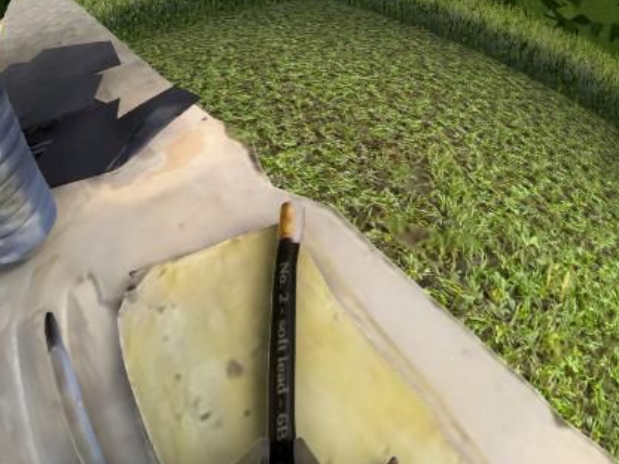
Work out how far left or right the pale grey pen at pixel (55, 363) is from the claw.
4 inches to the left
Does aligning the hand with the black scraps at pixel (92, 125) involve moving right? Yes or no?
no
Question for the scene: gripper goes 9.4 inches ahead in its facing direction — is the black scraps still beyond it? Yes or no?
no
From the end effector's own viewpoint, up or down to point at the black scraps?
up
